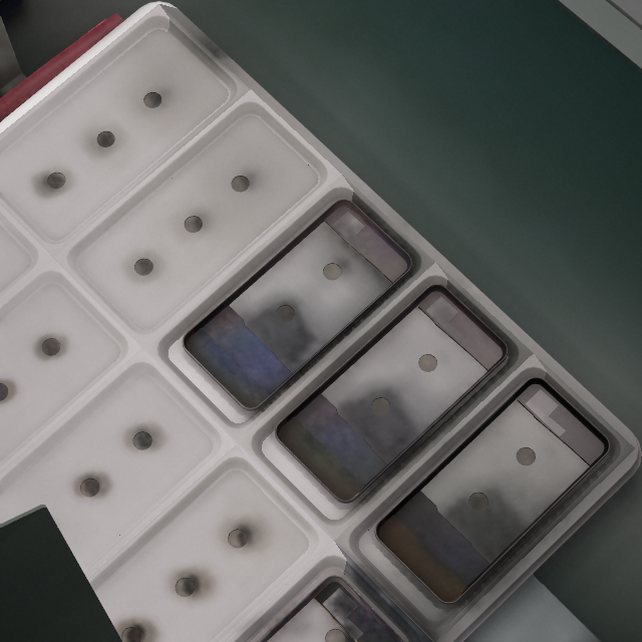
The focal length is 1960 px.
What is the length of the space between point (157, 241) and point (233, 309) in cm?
7.8

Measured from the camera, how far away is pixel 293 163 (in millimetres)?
1457

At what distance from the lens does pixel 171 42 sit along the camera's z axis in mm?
1494

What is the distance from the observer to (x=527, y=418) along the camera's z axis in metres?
1.38

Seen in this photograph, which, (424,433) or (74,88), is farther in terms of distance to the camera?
(74,88)

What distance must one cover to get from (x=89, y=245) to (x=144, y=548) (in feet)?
0.76

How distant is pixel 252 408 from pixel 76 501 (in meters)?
0.14

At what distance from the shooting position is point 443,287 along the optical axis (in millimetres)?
1411

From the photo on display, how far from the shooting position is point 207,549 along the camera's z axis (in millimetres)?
1350

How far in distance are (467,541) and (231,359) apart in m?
0.21

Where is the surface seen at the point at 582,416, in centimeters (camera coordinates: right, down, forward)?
(18.4, 6.7, 137.6)

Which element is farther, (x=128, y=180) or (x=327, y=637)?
(x=128, y=180)

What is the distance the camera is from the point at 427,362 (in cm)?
139.9

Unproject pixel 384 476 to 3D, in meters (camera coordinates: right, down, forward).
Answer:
(0.045, 0.109, 1.368)

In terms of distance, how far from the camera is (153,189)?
1448 millimetres

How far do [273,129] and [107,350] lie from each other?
0.21m

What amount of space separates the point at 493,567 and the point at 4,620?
0.58 m

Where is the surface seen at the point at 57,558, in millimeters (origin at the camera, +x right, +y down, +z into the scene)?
(-105, 94, 779)

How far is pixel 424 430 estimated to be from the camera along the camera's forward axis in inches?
54.25

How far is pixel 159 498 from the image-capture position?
1.36 m

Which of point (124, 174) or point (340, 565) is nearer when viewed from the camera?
point (340, 565)
